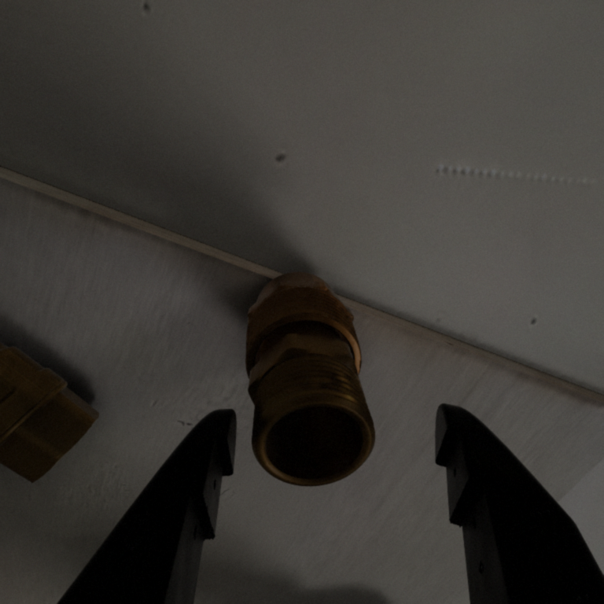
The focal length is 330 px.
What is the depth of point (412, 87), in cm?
10.8
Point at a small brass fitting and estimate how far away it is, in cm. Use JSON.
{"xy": [296, 395], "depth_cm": 6.1}
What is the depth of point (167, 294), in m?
0.12
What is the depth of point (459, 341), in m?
0.14
